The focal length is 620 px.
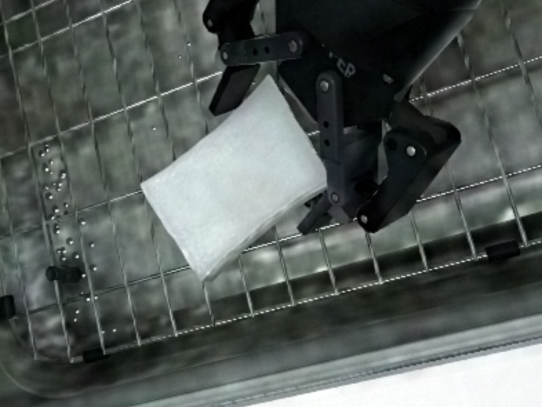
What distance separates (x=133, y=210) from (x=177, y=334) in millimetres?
104

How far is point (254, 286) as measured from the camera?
0.418 metres

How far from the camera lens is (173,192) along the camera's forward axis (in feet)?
1.272

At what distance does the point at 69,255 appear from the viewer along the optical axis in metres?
0.454

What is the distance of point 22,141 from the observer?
479mm

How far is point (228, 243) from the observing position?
373 mm

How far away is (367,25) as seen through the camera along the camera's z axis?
24.9 cm

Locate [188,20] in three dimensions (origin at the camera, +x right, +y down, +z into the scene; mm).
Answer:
(-62, -134, 462)

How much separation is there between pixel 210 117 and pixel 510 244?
8.48 inches

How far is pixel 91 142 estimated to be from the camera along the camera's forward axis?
465 millimetres

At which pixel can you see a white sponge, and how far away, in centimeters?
(275, 152), 37.6 centimeters

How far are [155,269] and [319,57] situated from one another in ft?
0.686

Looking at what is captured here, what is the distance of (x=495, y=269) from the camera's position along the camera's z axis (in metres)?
0.374

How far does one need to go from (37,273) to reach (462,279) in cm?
30.1

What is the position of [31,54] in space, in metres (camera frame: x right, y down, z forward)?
(-0.193, -0.119, 0.490)
